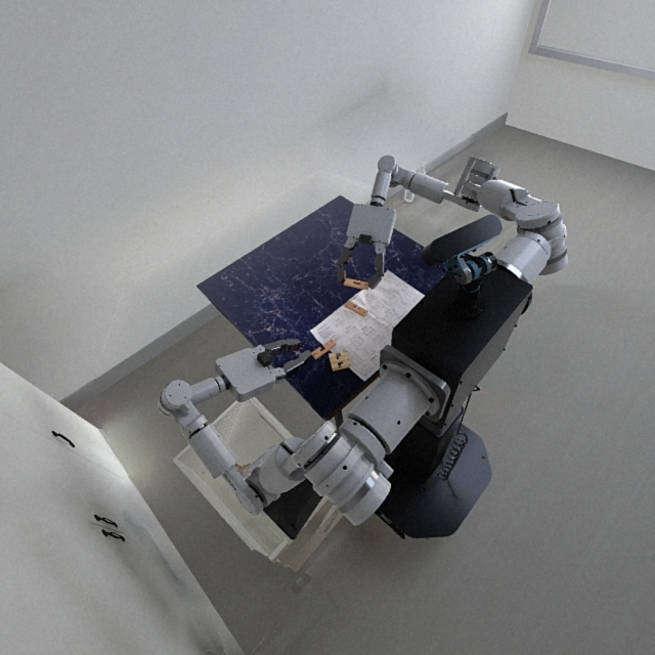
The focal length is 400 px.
Find the distance between point <249, 419> and the camera. Tell me briefly.
Its depth is about 159cm.

Where along the depth axis is point <250, 533>, counting from the camera? Tell me briefly.
Depth: 140cm.

Assess if point <393, 297> is at a larger distance from the camera than point <464, 362>.
Yes.

Note to self: check how much farther point <269, 427> is from the camera than point <445, 306>. Tell me briefly.
I'd say 76cm.

Please report the distance between the lens and point <380, 172>. Tell me briefly.
Roughly 143cm from the viewpoint.

Distance between point <464, 362> and point <250, 533> please
Tell me briefly.
~104cm

Report the point-to-point distance between point <393, 297> and point <269, 427>. Tell me briefly.
My estimate is 71cm.

